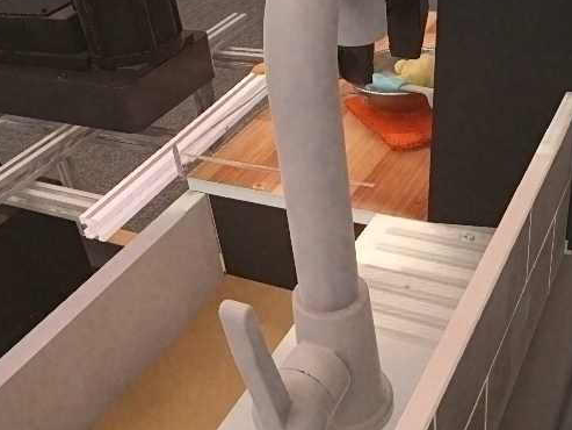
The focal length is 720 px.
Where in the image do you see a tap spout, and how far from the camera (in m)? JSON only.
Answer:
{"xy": [315, 0], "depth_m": 0.245}

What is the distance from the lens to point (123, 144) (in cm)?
71.4

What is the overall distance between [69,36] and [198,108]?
0.28 m

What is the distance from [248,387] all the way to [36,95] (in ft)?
1.63

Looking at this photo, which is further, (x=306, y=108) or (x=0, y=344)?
(x=0, y=344)

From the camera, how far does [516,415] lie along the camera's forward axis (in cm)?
41.3

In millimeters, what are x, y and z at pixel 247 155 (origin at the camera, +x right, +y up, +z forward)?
(-31, 49, 587)

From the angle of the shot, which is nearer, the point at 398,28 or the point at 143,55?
the point at 398,28

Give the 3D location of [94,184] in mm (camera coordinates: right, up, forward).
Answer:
(-441, 71, 1664)

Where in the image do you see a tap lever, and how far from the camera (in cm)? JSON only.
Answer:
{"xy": [295, 399], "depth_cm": 29.1}

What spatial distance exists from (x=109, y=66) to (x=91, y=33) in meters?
0.03

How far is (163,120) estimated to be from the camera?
1901mm

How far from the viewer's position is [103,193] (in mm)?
1623

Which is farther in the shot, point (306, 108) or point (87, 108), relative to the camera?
point (87, 108)

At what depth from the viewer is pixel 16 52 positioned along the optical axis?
692mm

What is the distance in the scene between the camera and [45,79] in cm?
66.3

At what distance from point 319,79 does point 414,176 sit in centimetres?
28.8

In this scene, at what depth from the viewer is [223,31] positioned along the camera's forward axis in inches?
33.33

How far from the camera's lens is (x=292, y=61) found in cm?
24.8
